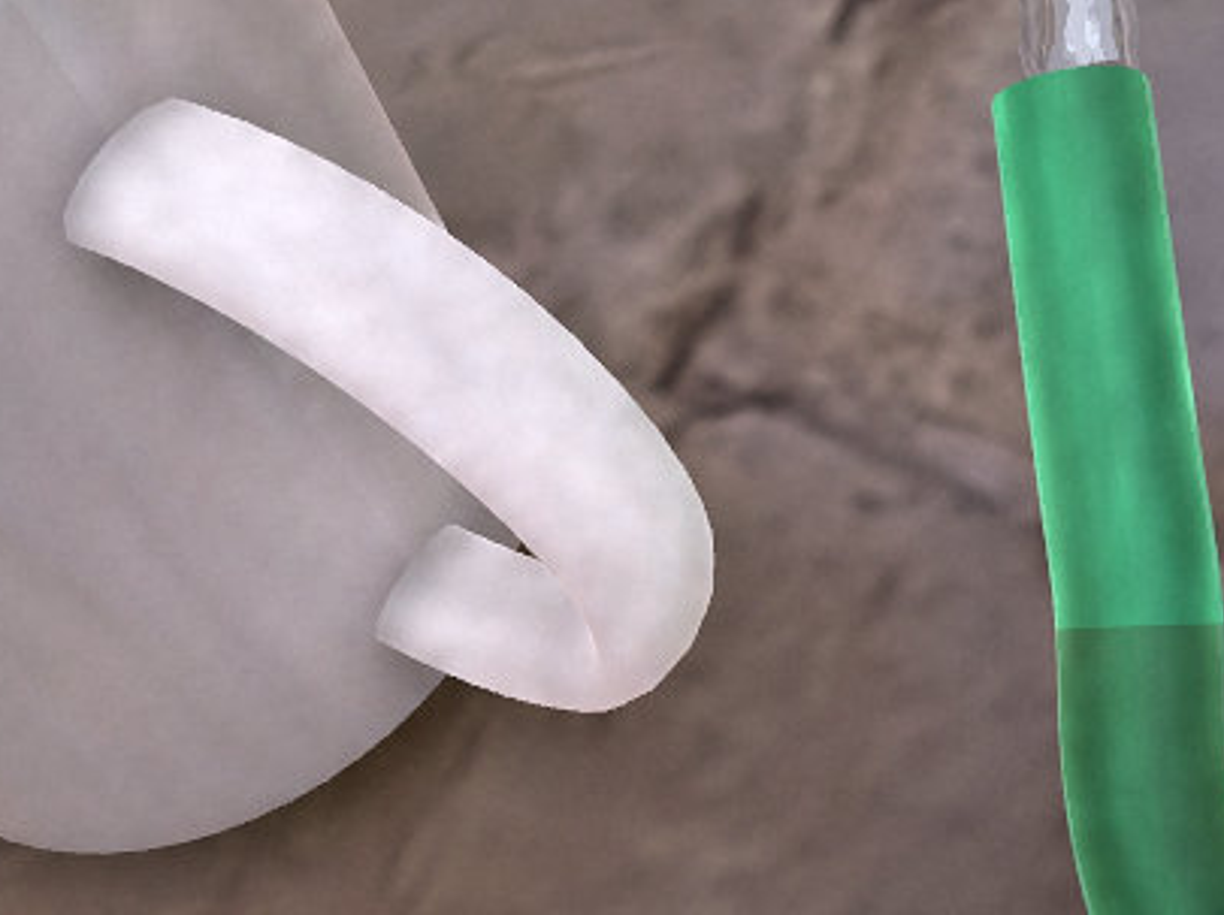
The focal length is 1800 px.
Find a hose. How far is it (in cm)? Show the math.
Position in the image: (1101, 125)
Edge pixels: (1040, 509), (1205, 485)
Span in pixels = √((1205 − 1040)² + (509 − 485)²) = 167 px
Physical span ≈ 1.3 cm
Depth = focal length × physical span ÷ span in pixels = 1800 × 1.3 ÷ 167 = 14.0 cm
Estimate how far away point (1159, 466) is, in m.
0.138
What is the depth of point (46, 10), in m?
0.124
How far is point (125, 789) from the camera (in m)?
0.176
